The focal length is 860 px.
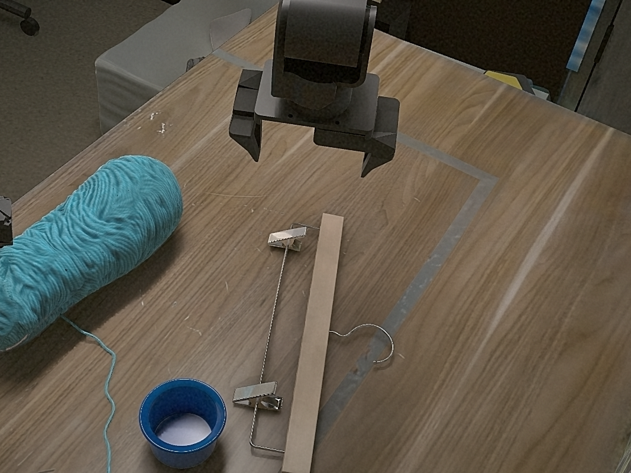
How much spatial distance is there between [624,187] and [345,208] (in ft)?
1.294

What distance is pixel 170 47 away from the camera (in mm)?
2282

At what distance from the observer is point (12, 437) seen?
822 mm

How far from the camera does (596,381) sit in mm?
944

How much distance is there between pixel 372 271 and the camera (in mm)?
1021

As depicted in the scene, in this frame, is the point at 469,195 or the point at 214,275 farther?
the point at 469,195

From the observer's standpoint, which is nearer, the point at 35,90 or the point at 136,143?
the point at 136,143

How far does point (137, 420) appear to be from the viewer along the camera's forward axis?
2.787ft

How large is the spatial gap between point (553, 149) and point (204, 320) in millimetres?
576

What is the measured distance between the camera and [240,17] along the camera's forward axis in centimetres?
237.9

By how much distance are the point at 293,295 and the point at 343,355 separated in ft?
0.317

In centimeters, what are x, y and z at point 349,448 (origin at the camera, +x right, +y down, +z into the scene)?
(3.3, 21.1, 85.4)

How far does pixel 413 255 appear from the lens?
3.433 feet

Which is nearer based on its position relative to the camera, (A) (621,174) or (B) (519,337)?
(B) (519,337)

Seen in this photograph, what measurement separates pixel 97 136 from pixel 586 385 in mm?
1822

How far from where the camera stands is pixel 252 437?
85.1 centimetres

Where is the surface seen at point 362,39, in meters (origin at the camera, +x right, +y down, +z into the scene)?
(0.036, -0.150, 0.658)
